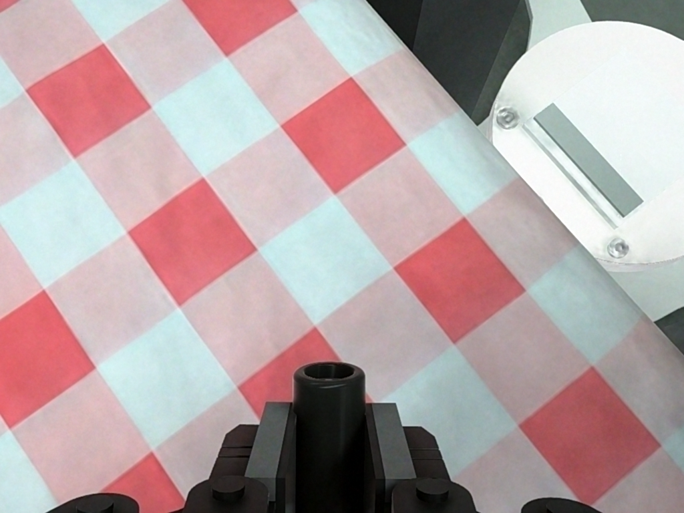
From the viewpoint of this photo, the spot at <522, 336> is 31 centimetres away.
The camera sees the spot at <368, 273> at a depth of 31 centimetres.
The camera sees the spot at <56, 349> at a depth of 31 centimetres.
